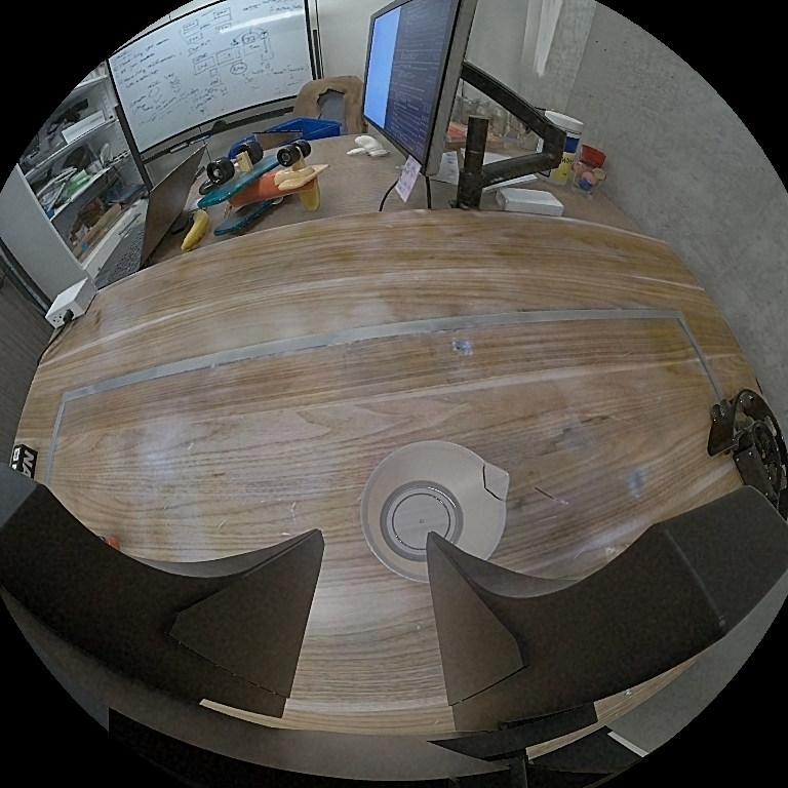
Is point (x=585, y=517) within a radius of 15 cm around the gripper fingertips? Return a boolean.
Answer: false
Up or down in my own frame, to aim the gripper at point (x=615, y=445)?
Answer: down
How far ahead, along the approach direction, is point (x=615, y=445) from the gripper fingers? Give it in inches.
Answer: 4.9
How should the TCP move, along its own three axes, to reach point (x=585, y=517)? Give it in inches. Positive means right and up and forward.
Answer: (+7.2, -3.8, +2.8)
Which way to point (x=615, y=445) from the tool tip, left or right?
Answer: right
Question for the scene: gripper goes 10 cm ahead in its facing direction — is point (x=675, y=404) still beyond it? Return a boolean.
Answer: true
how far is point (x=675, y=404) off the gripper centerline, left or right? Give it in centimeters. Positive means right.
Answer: +37.0
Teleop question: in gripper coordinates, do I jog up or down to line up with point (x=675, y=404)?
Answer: down
